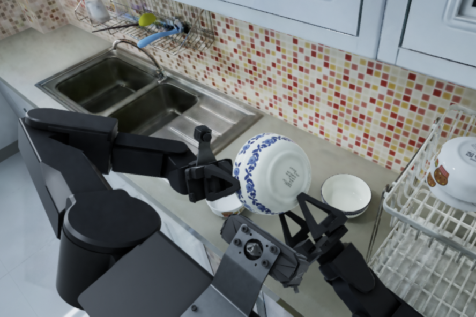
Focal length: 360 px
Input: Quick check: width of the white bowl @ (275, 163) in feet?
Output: Roughly 0.5 feet.
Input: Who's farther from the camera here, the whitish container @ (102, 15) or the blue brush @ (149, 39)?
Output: The whitish container.
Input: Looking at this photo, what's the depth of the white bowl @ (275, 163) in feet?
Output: Roughly 2.0 feet.
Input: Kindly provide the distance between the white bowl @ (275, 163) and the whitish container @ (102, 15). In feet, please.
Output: Roughly 4.9 feet.
